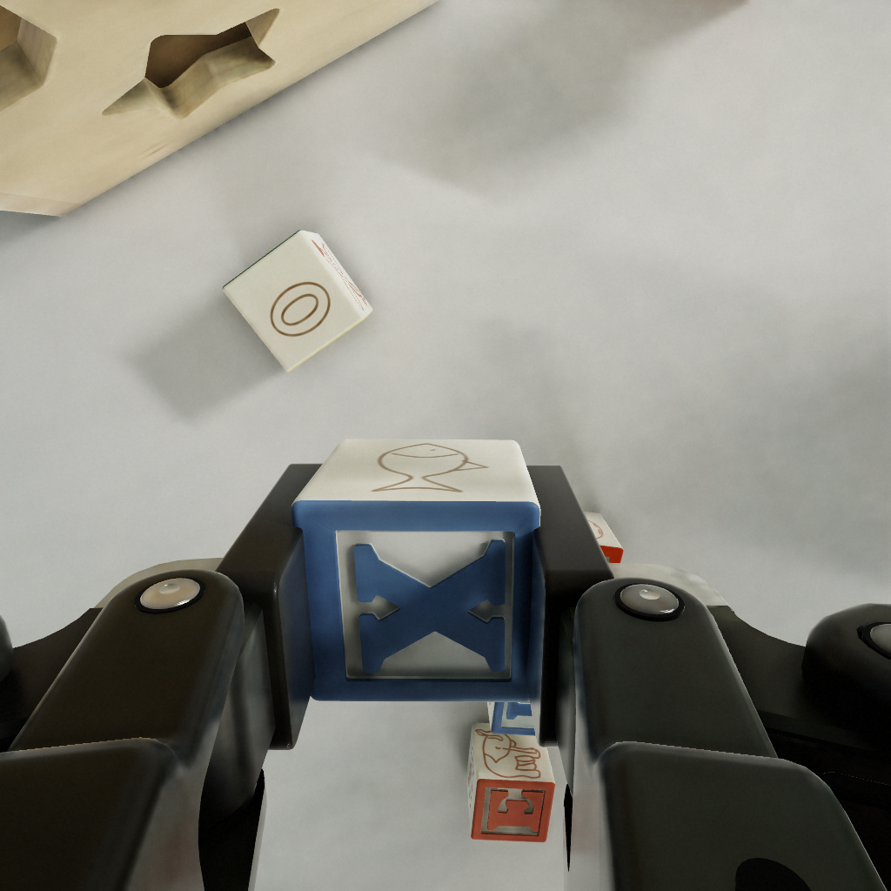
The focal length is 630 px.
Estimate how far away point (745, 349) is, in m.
0.22
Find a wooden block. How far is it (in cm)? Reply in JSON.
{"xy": [416, 534], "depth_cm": 7.6}
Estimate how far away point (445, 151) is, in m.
0.20
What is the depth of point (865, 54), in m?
0.20
